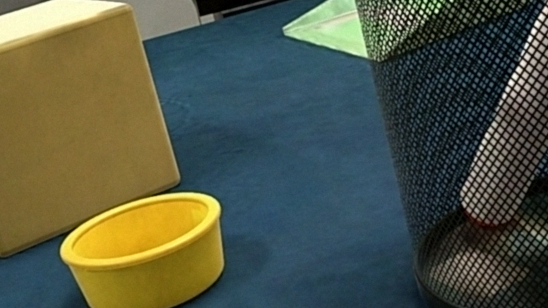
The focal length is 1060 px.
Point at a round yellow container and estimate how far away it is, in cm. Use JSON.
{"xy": [174, 249], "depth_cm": 29.0}
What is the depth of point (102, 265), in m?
0.29
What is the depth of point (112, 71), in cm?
37.6
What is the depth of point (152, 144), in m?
0.39
